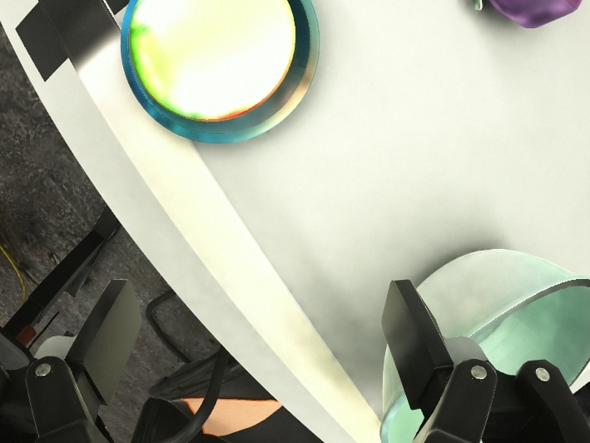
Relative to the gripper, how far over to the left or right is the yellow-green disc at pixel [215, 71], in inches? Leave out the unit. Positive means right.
-0.7
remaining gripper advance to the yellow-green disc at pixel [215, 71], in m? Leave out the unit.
0.041
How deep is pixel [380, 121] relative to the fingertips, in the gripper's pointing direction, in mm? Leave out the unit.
73
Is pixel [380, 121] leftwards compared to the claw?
No.
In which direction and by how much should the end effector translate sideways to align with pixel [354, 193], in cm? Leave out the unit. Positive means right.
4.9
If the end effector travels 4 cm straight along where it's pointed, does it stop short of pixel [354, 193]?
Yes.
